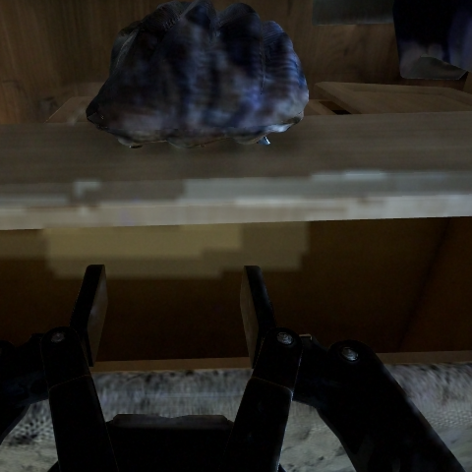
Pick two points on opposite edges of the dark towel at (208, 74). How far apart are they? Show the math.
True size ≈ 10.7 cm
Endpoints: (109, 74), (303, 74)
Size in pixels = 303 - 109 = 194 px
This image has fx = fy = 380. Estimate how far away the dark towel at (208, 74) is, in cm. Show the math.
Distance = focal length × true size / size in pixels = 380 × 10.7 / 194 = 21.0 cm
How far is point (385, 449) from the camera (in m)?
0.097
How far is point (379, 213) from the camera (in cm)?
18.4
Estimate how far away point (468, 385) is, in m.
0.170
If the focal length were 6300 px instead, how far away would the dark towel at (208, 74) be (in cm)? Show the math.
Distance = focal length × true size / size in pixels = 6300 × 10.7 / 194 = 347.5 cm
